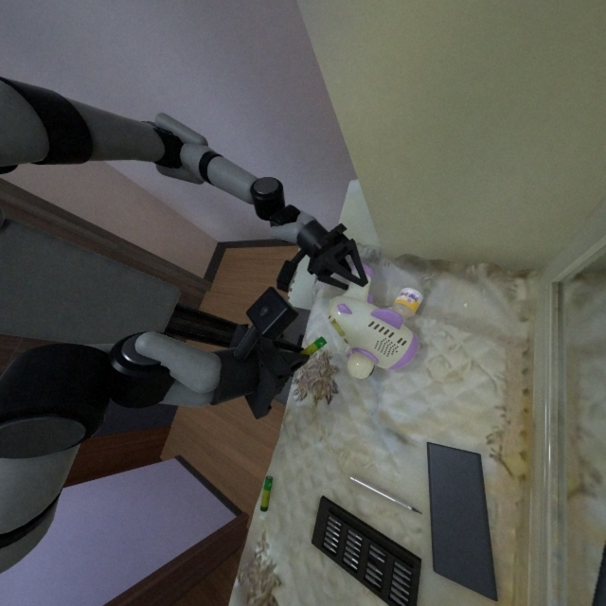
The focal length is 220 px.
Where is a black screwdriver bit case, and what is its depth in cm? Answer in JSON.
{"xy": [366, 533], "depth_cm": 31.7}
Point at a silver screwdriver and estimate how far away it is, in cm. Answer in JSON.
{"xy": [362, 482], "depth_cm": 33.7}
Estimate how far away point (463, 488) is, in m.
0.281
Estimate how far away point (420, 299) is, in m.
0.367
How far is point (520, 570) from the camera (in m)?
0.245
